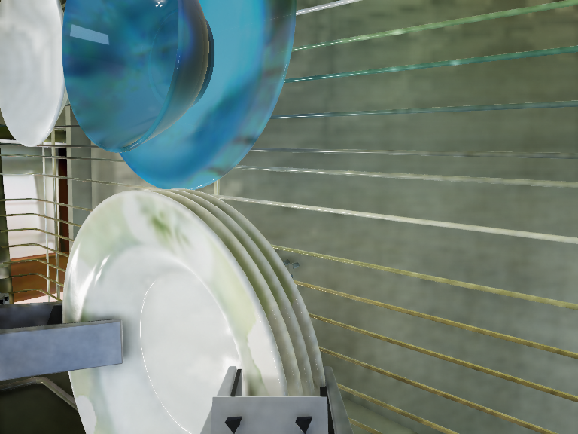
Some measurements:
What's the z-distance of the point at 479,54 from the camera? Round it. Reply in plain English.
0.25 meters, roughly.
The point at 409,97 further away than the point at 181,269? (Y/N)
Y
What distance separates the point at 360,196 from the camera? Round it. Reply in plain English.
About 0.31 meters.
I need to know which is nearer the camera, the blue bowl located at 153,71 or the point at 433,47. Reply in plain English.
Looks like the point at 433,47.
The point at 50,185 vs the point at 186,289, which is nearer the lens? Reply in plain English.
The point at 186,289, it seems.
